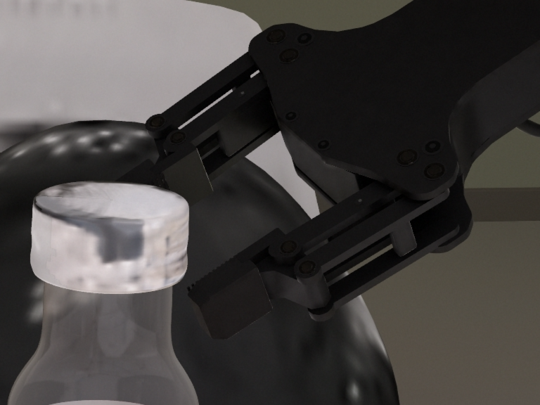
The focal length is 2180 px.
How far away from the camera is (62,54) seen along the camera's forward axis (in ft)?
4.797

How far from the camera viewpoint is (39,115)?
1.455 meters

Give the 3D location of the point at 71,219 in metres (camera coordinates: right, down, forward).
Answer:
(-0.051, 0.004, 0.555)

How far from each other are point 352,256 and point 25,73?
88.2cm

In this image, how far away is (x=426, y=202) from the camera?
1.920ft

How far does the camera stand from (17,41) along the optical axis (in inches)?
57.32

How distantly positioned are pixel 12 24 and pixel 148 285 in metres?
0.917

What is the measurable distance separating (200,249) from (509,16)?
713mm

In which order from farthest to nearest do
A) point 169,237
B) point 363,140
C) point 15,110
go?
1. point 15,110
2. point 363,140
3. point 169,237

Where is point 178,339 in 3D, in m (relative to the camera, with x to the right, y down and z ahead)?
(-0.054, 0.081, 1.291)

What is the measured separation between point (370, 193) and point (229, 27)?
89.7cm

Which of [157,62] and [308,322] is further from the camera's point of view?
[157,62]

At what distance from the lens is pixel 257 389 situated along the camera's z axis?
1.301 m

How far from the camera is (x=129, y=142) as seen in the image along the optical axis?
4.419 ft

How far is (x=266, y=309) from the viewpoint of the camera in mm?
595

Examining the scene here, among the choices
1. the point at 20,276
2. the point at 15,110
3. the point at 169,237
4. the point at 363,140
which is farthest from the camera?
the point at 15,110

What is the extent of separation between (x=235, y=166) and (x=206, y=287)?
0.776m

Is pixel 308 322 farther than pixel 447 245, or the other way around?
pixel 308 322

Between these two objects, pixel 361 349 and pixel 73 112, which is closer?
pixel 361 349

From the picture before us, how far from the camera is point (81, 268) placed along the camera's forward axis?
1.827 feet

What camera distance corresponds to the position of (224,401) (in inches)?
50.78

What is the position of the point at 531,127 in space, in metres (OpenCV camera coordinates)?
(0.080, -0.023, 0.663)

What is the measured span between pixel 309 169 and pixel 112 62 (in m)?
0.857
